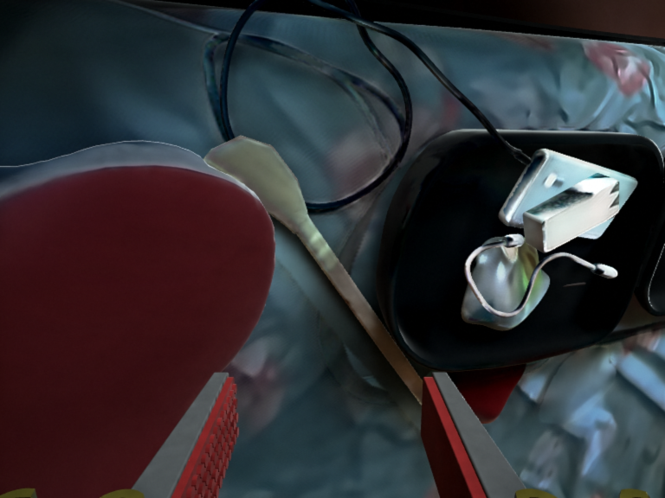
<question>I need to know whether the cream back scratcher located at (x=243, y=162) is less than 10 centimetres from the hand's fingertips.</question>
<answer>no</answer>
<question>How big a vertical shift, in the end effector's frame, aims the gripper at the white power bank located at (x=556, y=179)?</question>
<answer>up by 6.1 centimetres</answer>
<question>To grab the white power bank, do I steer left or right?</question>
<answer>right</answer>
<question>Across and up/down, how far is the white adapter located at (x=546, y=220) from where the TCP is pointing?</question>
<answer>right by 15.7 centimetres and up by 3.3 centimetres</answer>
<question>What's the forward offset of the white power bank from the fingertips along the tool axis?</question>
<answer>about 21.4 centimetres</answer>
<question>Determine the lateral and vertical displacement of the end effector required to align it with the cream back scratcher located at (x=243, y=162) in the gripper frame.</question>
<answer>left by 5.9 centimetres and up by 7.4 centimetres</answer>
